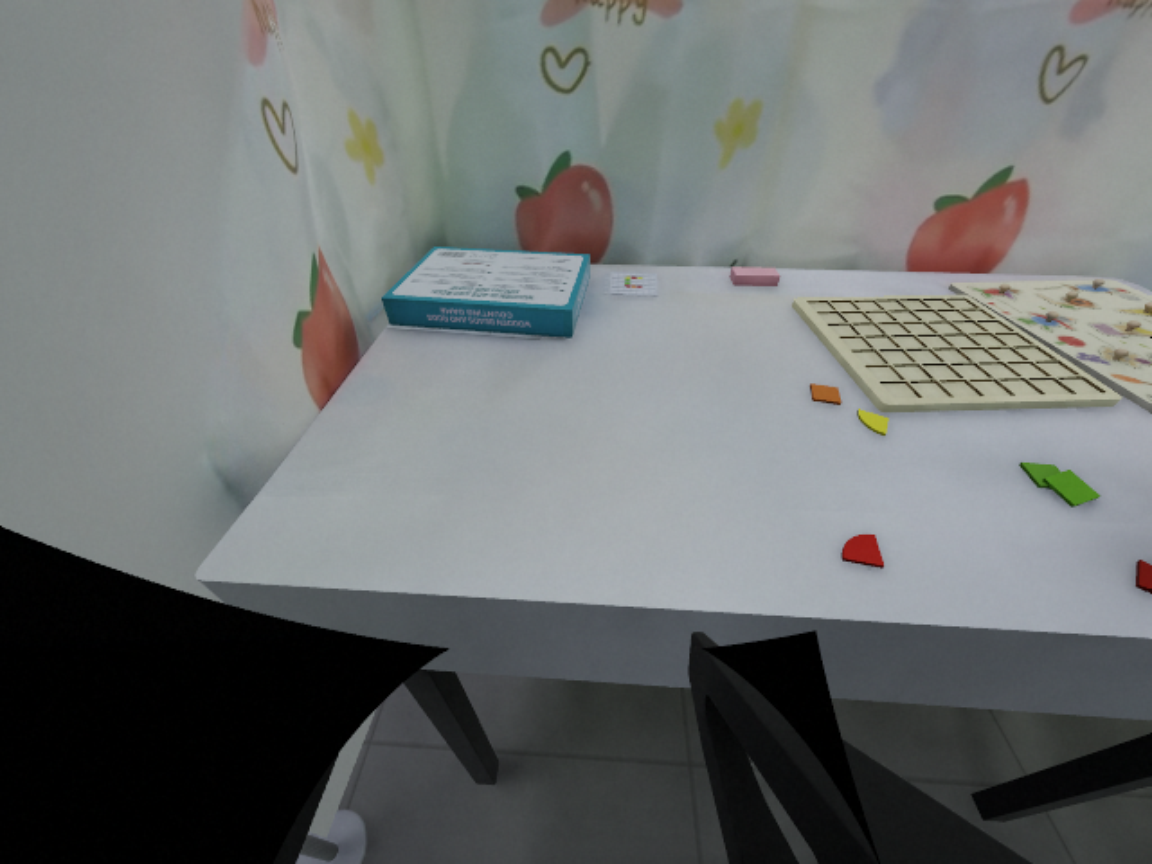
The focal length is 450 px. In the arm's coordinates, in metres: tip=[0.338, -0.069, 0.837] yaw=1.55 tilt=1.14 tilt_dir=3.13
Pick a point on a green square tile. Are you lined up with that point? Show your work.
Green square tile: at (1064, 485)
Where the gripper would land, going straight down: below the image
Error right in the image: about 0.378 m
Error up in the image: about 0.174 m
Image right, in the arm's axes = (cos(yaw), sin(yaw)) = (cos(1.55), sin(1.55)) = (0.021, 1.000)
Image up, in the arm's axes = (-sin(yaw), cos(yaw)) = (-1.000, 0.021)
Move = error right * image right + error up * image up = 0.378 * (0.021, 1.000) + 0.174 * (-1.000, 0.021) = (-0.166, 0.382) m
Target = tip + move = (0.338, -0.069) + (-0.166, 0.382) = (0.172, 0.313) m
Distance to move = sqrt((-0.166)^2 + 0.382^2) = 0.417 m
Lined up (within 0.02 m)? 0.417 >= 0.02, so no
